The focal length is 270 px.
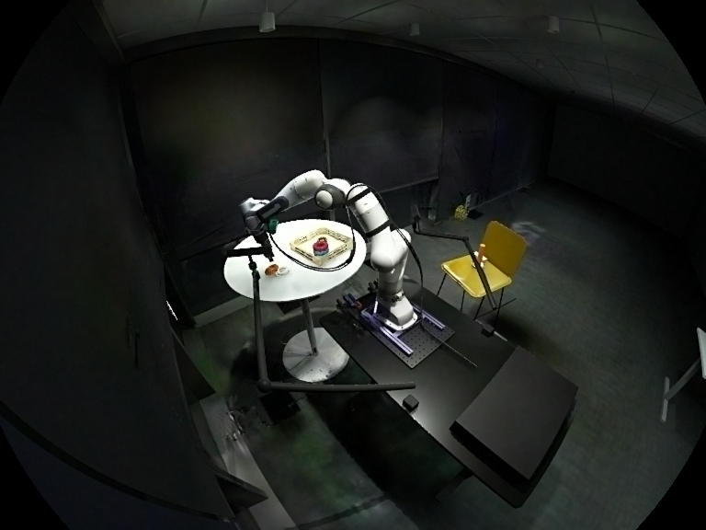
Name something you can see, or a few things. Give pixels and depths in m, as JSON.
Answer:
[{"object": "yellow chair", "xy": [504, 246], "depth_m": 1.821}, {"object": "wooden tray", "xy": [304, 251], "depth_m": 1.552}]

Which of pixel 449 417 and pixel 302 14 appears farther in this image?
pixel 302 14

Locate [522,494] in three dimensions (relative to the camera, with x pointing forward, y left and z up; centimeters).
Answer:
(53.0, -57.3, -77.5)

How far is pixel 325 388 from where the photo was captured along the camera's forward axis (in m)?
0.658

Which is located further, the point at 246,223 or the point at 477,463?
the point at 246,223

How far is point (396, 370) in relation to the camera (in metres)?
1.039

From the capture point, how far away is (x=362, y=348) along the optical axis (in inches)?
45.05

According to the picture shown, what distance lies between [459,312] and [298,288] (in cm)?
84.5

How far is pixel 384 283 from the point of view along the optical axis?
3.698 feet

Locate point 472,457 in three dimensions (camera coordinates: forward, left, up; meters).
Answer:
(0.692, -0.416, -0.669)

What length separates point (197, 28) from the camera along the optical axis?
1164 mm

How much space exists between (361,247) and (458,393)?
3.369 feet

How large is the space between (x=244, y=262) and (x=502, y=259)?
1.853 meters

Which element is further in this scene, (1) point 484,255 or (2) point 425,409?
(1) point 484,255

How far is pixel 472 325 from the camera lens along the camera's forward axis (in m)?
1.216

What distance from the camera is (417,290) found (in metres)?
1.457

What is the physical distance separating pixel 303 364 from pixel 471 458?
5.537 feet

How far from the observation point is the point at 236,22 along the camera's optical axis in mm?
1302
